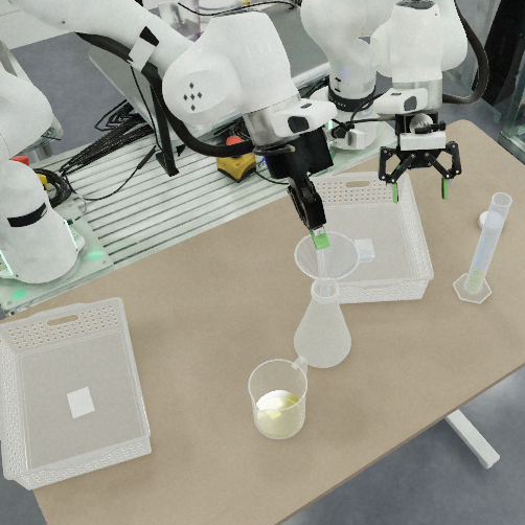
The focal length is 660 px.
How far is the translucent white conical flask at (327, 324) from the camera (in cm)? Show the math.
Actual size ≈ 7.9 cm
Opposite edges: (300, 324), (346, 324)
Size in the image = 346 - 300 = 46 px
Depth = focal length · actual size / size in the image = 660 · 7.9 / 46 = 113.3 cm
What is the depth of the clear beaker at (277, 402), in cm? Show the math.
Actual size ≈ 13.5 cm
Opposite edges: (277, 358), (277, 439)
Size in the image = 439 - 358 = 81 px
Depth = focal length · actual size / size in the image = 660 · 13.5 / 81 = 110.0 cm
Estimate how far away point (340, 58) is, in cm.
150.9
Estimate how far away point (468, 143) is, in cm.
157.1
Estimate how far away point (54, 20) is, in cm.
88.0
